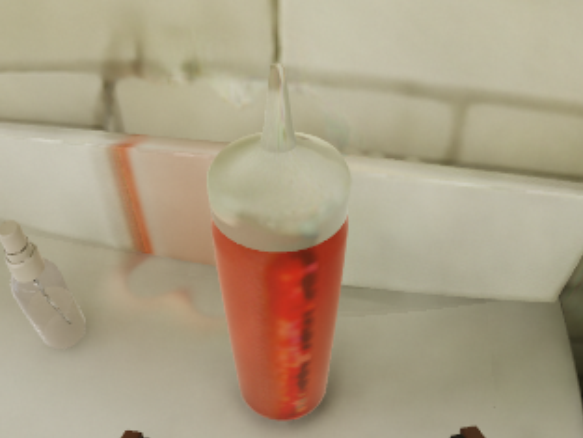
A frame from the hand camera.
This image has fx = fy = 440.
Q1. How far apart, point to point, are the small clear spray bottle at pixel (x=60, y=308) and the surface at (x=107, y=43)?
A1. I get 16.4 cm.

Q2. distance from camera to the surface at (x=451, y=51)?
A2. It's 20.7 cm away.

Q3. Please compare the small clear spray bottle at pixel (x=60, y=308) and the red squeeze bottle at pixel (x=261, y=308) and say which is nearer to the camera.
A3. The closer one is the red squeeze bottle.

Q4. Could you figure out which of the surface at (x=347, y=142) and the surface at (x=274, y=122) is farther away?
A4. The surface at (x=347, y=142), I'd say.

